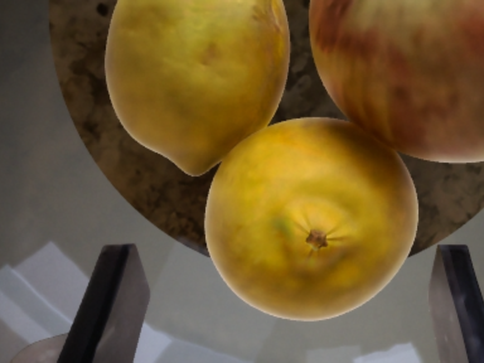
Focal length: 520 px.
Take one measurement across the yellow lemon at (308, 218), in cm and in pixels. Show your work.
Actual size: about 5.8 cm
Edge pixels: (220, 162), (395, 274)
Size in pixels = sqrt((395 - 220)^2 + (274 - 162)^2) = 208 px
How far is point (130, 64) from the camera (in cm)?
14.1
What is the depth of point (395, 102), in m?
0.125
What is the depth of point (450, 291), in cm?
11.8
